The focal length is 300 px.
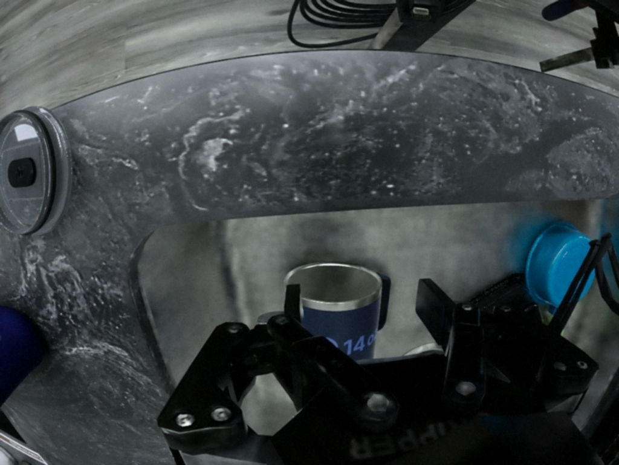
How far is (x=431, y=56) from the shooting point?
13.4 cm

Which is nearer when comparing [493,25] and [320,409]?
[320,409]

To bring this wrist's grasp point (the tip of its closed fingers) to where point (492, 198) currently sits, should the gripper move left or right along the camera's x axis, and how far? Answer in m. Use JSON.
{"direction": "right", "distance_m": 0.080}

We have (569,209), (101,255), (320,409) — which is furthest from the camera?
(569,209)

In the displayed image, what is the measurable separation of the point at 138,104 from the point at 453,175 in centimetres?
17.8

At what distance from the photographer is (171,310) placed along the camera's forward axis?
8.55 inches

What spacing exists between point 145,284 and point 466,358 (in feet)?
0.648

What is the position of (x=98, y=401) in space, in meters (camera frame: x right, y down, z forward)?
(-0.190, 0.152, 0.196)

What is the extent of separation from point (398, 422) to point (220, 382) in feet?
0.176

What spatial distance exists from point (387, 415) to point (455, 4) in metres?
0.349

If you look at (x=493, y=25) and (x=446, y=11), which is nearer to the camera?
(x=446, y=11)

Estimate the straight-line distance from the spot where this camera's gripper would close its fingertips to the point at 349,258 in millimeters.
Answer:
147

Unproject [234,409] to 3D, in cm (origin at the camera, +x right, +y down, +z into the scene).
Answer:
(-2.0, 4.7, 6.9)

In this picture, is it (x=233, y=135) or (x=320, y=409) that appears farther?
(x=233, y=135)

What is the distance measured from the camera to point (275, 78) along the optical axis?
137 mm

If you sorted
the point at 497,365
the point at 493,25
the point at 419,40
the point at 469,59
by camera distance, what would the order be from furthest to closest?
the point at 493,25
the point at 419,40
the point at 469,59
the point at 497,365

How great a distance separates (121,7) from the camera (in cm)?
80.4

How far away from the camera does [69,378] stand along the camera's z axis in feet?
0.623

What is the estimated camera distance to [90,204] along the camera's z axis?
15.1cm

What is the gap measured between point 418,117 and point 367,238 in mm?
180

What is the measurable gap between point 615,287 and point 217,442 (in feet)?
1.618

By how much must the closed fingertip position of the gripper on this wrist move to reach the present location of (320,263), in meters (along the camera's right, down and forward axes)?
(-0.017, -0.002, 0.143)

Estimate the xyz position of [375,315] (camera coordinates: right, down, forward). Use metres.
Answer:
(0.058, 0.073, 0.253)

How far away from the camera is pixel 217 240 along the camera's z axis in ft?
0.972

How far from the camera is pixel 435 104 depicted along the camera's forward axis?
14.1 cm

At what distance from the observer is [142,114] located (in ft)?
0.456

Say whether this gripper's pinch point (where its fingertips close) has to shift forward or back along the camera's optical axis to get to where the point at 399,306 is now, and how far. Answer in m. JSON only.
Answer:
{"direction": "forward", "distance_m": 0.166}
